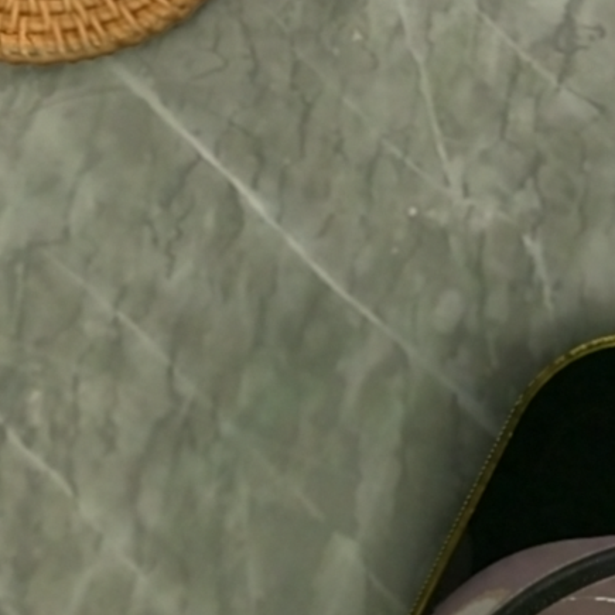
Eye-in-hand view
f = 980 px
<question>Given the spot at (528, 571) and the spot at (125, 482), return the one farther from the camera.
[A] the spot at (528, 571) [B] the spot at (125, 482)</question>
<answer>B</answer>
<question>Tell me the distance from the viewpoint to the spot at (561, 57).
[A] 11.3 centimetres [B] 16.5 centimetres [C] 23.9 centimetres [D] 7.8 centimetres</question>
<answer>C</answer>
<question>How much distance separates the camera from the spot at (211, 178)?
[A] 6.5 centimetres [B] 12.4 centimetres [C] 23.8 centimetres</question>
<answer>C</answer>
